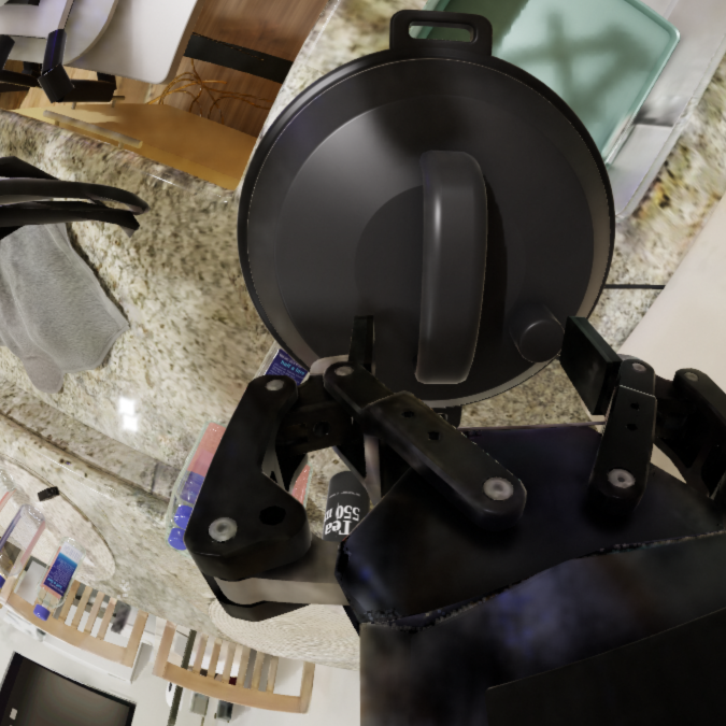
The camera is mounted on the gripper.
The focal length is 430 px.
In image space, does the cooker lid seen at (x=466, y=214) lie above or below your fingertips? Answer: Above.
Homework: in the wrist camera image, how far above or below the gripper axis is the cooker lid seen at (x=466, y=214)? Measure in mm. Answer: Up 38 millimetres.
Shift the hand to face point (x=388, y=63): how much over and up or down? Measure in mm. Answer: Left 31 millimetres, up 118 millimetres.
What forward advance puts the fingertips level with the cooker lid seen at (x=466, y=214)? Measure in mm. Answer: 38 millimetres.
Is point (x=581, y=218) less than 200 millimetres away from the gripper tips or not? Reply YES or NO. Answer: YES.
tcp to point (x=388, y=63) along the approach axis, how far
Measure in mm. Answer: 115 millimetres.
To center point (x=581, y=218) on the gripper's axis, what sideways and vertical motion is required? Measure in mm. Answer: Right 85 millimetres, up 30 millimetres.
